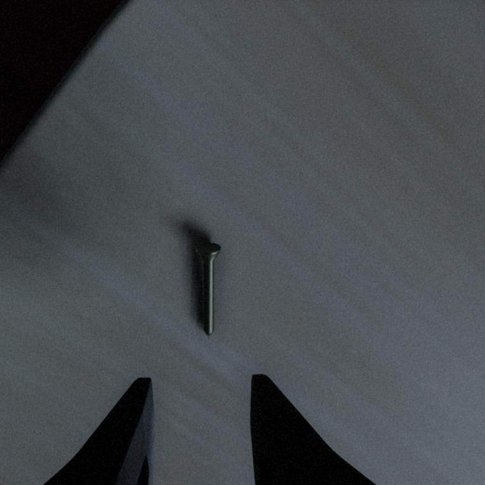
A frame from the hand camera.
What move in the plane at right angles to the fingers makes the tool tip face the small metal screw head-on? right 0.1 inches, up 0.9 inches
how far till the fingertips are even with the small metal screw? 0.9 inches
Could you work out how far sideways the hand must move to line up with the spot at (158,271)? left 0.4 inches
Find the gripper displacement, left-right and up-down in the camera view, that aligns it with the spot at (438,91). right 2.2 inches, up 2.2 inches
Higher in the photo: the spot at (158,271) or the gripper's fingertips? the spot at (158,271)
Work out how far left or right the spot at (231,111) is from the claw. right 0.3 inches
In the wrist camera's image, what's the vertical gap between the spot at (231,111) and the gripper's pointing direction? up 2.1 inches
